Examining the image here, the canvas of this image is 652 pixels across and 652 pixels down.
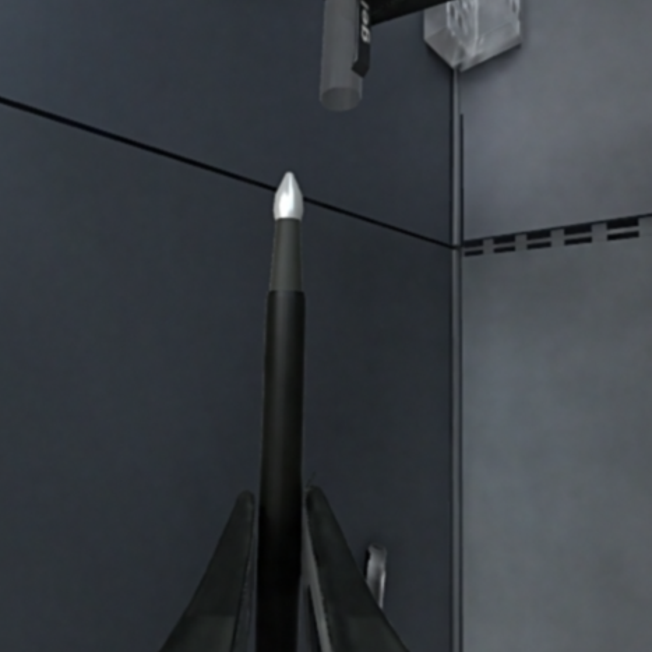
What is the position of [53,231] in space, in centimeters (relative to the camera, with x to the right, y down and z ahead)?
(-9.5, -3.3, 11.3)

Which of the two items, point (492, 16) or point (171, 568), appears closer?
point (171, 568)

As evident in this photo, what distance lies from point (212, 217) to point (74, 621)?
16.0 cm

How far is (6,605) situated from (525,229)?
36.7 cm

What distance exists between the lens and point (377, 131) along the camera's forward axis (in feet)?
0.817

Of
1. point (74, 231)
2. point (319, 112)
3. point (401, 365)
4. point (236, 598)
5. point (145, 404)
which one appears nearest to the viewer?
point (236, 598)

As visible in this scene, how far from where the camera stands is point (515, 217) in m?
0.313

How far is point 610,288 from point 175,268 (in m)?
0.291

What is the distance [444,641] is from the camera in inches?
13.14

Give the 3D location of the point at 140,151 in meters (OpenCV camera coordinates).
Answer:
(-0.076, -0.071, 0.133)

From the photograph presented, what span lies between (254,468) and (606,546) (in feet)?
0.856

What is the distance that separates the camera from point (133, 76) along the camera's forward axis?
12.9 cm

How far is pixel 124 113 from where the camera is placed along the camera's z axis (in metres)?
0.128

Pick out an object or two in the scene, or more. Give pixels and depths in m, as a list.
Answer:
- black pen (289, 462): 0.088 m

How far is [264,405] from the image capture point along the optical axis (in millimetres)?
90

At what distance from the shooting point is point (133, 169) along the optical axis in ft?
0.430

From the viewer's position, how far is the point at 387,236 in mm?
261

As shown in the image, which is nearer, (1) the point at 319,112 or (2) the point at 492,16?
(1) the point at 319,112
